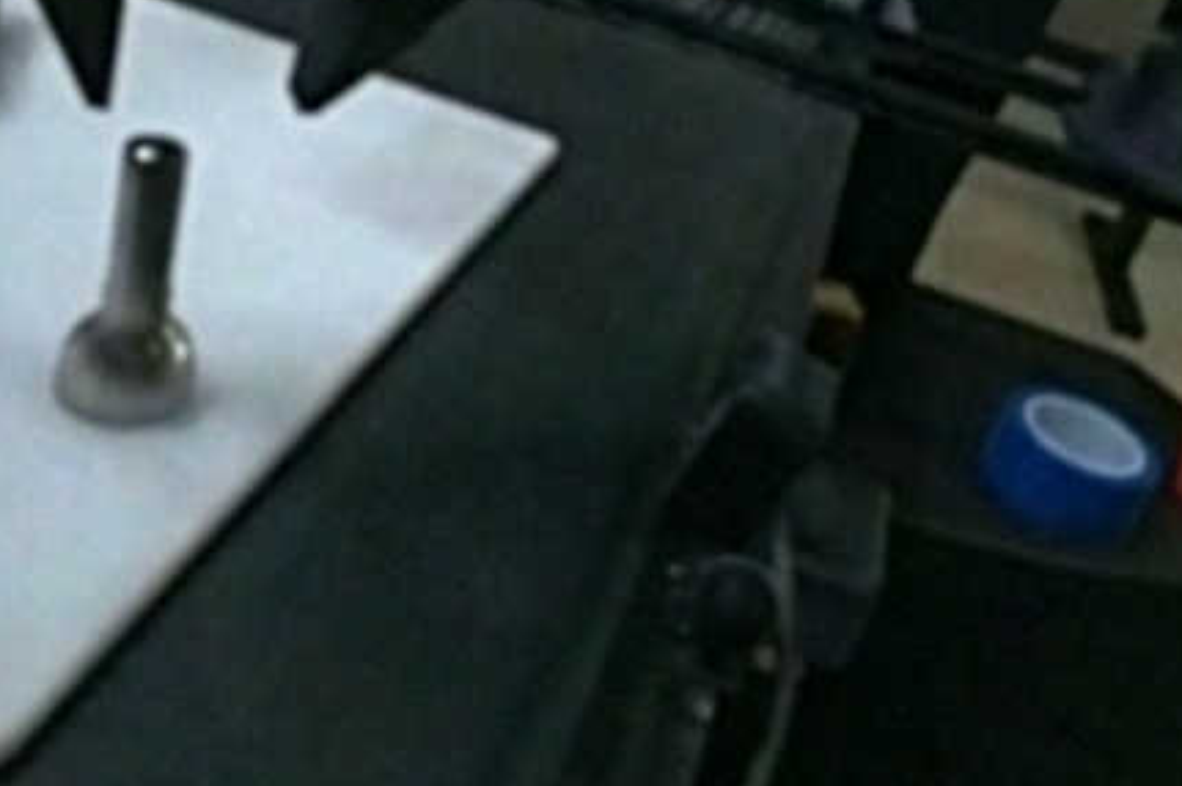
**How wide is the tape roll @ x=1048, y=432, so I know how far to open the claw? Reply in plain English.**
I'd estimate 99 mm.

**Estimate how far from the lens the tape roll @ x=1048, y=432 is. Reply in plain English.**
Estimated at 852 mm.

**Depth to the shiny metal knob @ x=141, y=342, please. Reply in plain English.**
Maybe 303 mm.

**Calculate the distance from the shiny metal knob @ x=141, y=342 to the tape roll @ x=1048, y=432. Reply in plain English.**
Approximately 668 mm.

